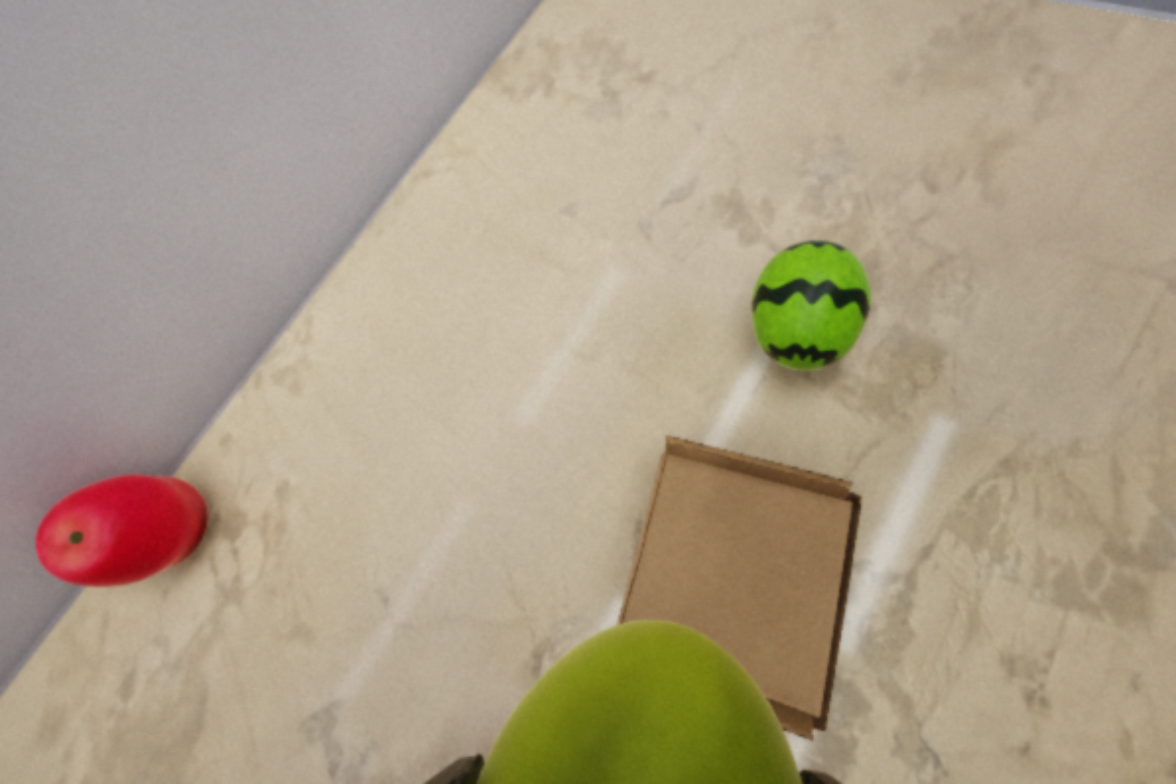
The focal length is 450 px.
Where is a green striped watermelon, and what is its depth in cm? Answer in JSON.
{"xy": [800, 308], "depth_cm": 26.0}
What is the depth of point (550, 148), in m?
0.418
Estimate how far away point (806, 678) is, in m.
0.210
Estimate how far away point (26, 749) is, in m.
0.330
